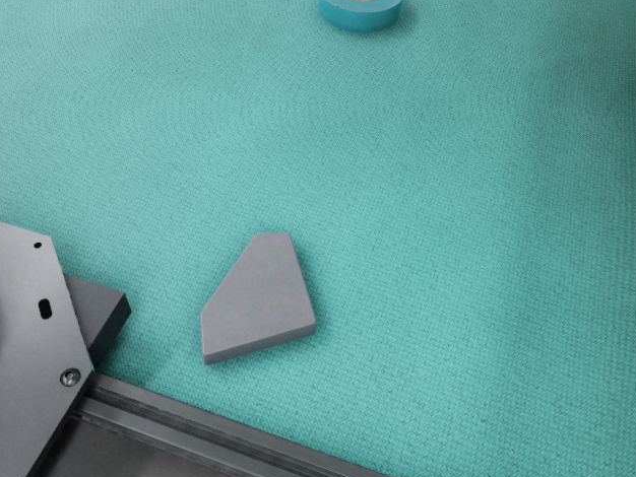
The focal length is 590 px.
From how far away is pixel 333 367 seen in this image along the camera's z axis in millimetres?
305

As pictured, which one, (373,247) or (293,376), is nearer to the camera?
(293,376)

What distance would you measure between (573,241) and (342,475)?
0.684 feet

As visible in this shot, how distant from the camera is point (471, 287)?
339 millimetres

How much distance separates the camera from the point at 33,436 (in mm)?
241

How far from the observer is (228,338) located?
0.30 m

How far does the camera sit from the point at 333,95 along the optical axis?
1.440ft

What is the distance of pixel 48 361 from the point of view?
0.861 feet

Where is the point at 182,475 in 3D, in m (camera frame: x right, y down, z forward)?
(-0.062, 0.109, 0.271)

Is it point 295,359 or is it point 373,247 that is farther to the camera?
point 373,247

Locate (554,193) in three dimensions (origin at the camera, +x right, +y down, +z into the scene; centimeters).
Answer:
(15.5, -3.0, 38.8)

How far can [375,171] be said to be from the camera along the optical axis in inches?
15.48

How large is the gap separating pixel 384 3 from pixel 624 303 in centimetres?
29.9

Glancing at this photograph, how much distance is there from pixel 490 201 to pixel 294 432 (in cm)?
19.7

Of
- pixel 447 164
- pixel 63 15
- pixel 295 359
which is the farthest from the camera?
pixel 63 15

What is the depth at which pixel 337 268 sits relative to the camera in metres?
0.34

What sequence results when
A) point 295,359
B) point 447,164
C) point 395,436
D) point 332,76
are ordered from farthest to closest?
1. point 332,76
2. point 447,164
3. point 295,359
4. point 395,436

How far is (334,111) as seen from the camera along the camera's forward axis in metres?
0.43

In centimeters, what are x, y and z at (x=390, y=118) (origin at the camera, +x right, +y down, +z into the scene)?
(5.3, -8.7, 42.6)

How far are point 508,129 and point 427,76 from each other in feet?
0.26

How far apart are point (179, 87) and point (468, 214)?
0.23m

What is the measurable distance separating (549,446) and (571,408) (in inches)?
0.98

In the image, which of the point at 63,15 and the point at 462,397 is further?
the point at 63,15
